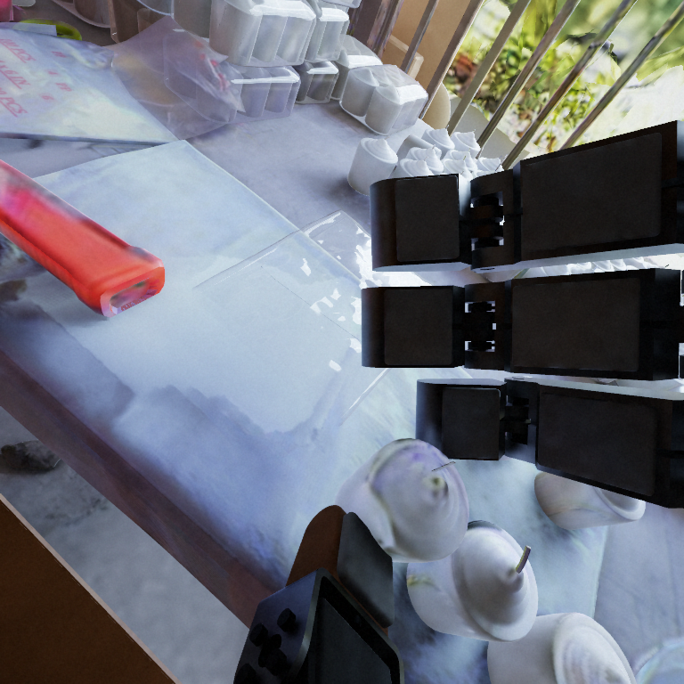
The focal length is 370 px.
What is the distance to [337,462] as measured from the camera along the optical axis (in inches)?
7.27

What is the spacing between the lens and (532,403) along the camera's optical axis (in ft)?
0.464

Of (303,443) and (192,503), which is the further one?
(303,443)

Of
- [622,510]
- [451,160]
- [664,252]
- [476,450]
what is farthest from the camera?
[451,160]

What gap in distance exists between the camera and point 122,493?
0.553ft

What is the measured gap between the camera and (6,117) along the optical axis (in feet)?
0.749

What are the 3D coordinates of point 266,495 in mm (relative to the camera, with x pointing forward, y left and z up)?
(163, 33, -68)

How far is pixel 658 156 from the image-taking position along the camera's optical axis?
9.5 cm

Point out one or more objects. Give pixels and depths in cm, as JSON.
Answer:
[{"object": "white candle", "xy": [500, 574], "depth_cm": 13.1}, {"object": "candle pack", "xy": [333, 40], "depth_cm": 38.7}]

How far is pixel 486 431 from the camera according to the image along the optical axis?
0.137 meters

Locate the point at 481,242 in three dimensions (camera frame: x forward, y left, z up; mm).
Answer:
(128, -48, 34)

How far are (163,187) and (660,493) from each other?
0.956 ft

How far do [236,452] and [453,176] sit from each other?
0.468 ft

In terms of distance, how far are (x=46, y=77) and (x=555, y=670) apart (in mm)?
419

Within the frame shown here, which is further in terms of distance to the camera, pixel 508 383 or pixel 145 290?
pixel 145 290

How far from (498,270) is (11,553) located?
1.868ft

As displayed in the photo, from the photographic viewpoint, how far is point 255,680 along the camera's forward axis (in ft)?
0.245

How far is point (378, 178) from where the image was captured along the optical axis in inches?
13.42
